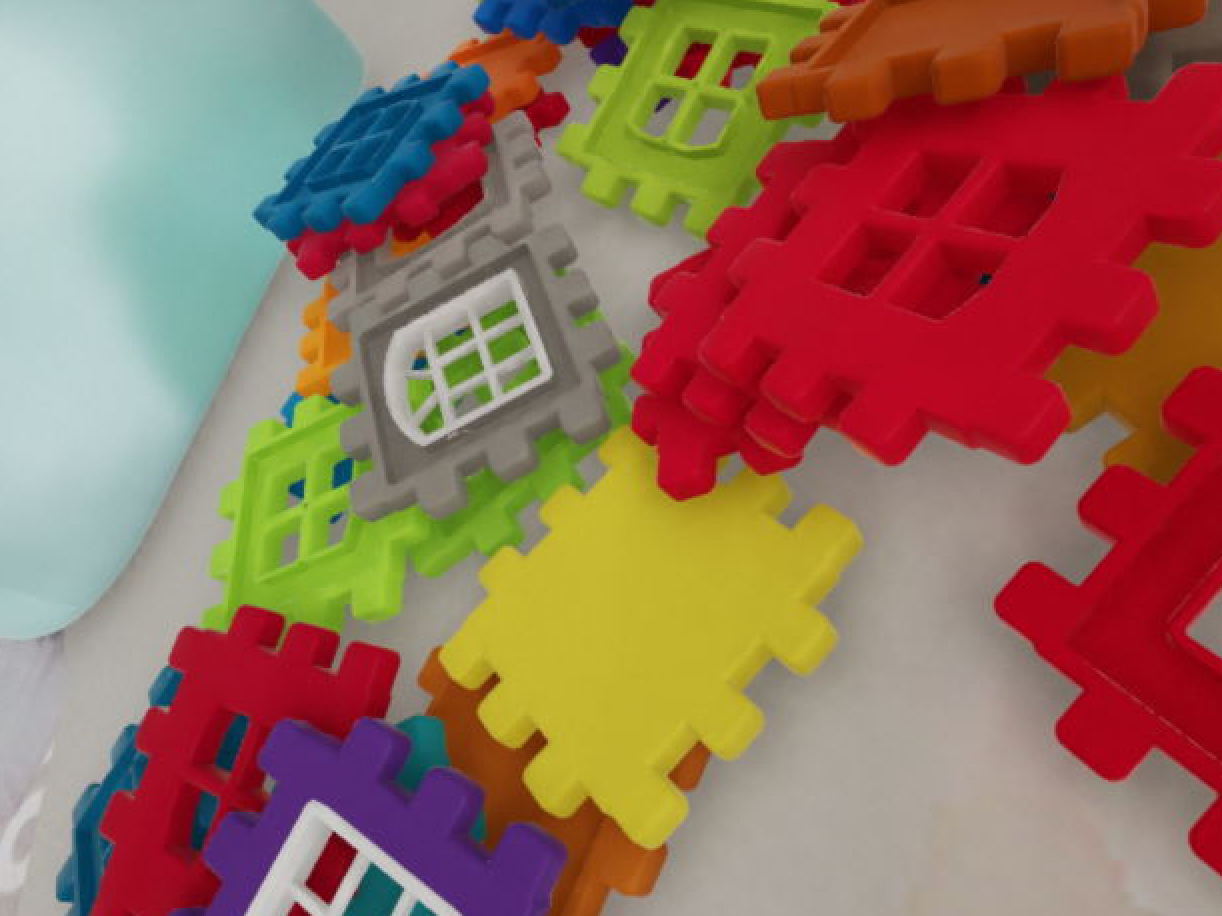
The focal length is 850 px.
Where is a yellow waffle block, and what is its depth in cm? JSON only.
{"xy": [579, 645], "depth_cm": 12.3}
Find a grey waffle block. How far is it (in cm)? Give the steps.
Location: (445, 311)
Edges: (340, 443), (597, 307)
Size in pixels = sqrt((597 - 340)^2 + (443 - 307)^2) = 291 px
Physical size: about 5.5 cm
Distance = focal length * physical size / size in pixels = 850 * 5.5 / 291 = 16.1 cm
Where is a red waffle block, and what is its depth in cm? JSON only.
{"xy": [981, 395], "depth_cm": 8.6}
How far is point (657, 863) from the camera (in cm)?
11.1
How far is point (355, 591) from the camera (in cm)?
15.2
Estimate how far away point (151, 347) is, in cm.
22.8
